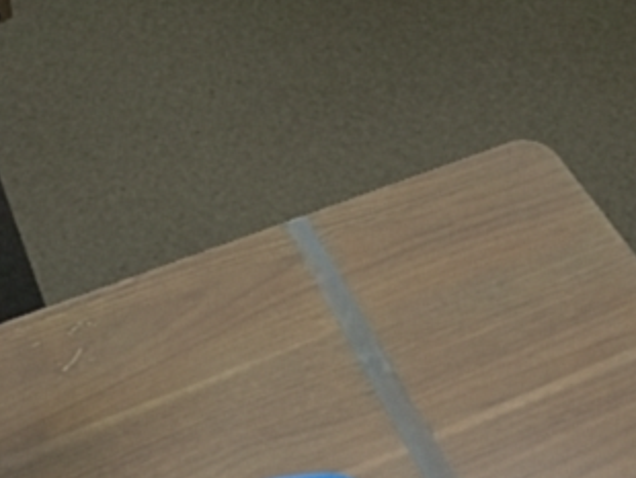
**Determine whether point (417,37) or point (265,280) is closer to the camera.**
point (265,280)

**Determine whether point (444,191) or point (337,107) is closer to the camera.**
point (444,191)

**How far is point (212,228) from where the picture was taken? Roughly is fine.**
roughly 7 feet

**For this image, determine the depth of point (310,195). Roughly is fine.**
roughly 7 feet

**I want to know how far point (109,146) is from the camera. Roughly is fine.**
roughly 7 feet

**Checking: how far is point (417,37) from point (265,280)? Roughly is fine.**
roughly 5 feet

